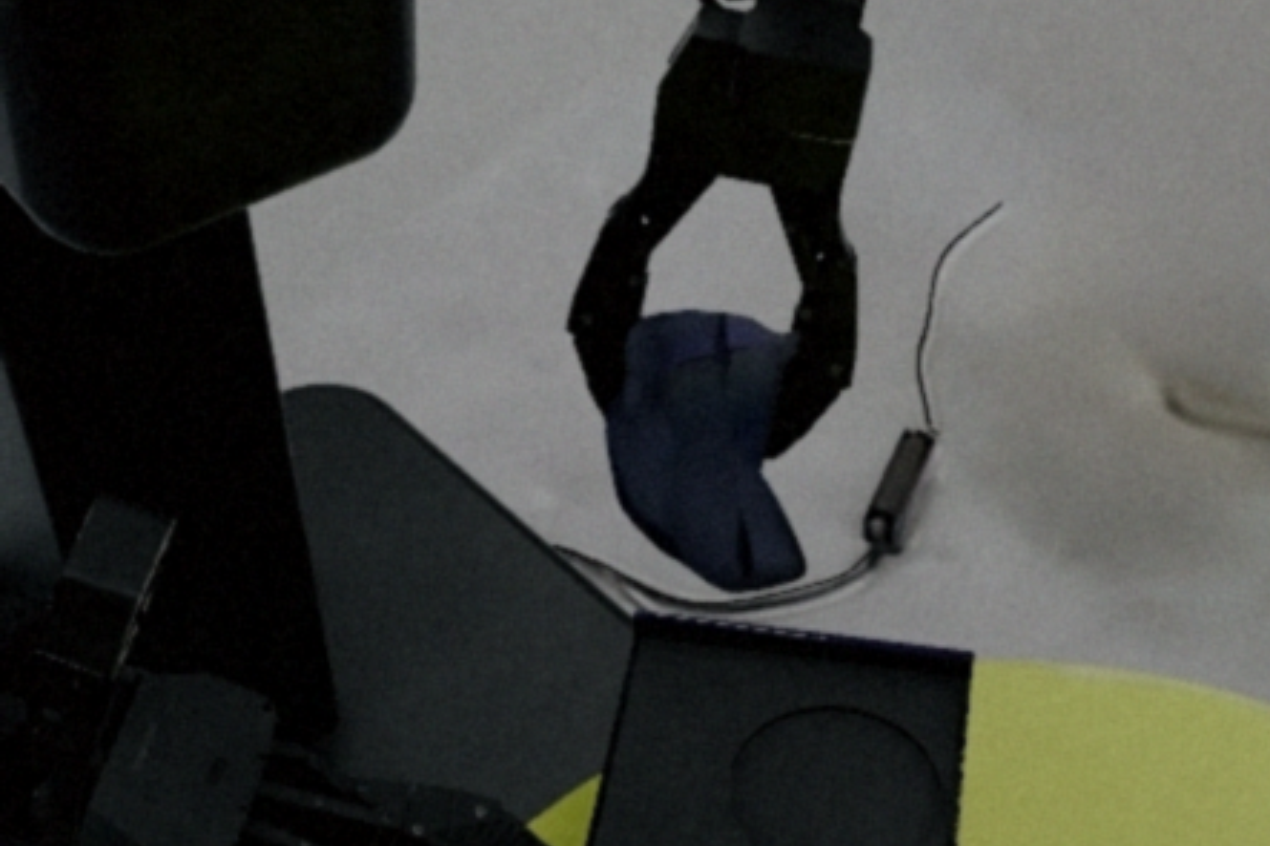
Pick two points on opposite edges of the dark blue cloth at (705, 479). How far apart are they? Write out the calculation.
Actual size ≈ 11.7 cm
Opposite edges: (699, 310), (709, 584)
Apparent size = √((709 − 699)² + (584 − 310)²) = 274 px
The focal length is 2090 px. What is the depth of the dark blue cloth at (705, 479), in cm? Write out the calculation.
Depth = focal length × actual size / apparent size = 2090 × 11.7 / 274 = 89.2 cm
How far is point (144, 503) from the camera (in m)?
1.172
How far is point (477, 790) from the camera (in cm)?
138.0
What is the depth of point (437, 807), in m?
0.818
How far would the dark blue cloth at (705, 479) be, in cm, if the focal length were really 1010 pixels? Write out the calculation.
Depth = focal length × actual size / apparent size = 1010 × 11.7 / 274 = 43.1 cm
